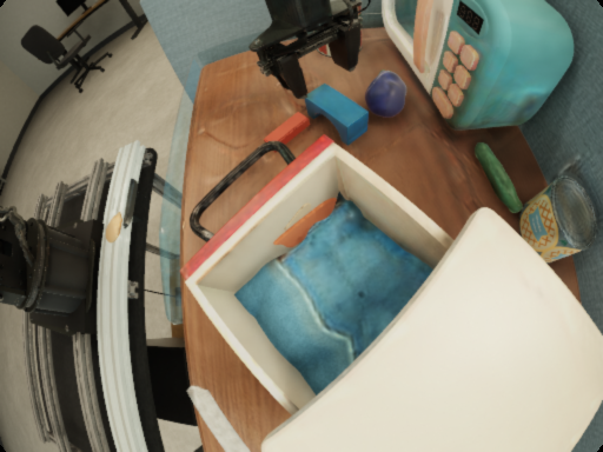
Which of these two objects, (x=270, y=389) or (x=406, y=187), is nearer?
(x=270, y=389)

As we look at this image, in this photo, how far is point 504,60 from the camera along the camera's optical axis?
11.4 centimetres

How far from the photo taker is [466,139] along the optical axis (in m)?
0.216

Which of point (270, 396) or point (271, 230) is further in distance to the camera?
point (270, 396)

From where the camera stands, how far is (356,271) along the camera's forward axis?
15.4 cm

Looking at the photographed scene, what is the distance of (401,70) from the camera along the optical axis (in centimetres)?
26.0

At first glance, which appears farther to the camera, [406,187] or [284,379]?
[406,187]

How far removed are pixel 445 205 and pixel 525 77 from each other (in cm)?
13.9

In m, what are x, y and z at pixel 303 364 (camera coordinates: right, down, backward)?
(0.001, 0.083, -0.138)

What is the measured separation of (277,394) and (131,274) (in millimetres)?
260

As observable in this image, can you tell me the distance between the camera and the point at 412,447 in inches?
2.72

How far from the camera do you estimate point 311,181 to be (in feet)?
0.452

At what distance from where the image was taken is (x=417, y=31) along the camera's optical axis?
17.7 centimetres

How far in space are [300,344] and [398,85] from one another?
0.233 metres

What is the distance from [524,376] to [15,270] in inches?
14.83

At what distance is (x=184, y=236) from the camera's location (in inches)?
9.29

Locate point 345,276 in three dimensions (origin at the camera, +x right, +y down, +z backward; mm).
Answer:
(27, 31, -155)
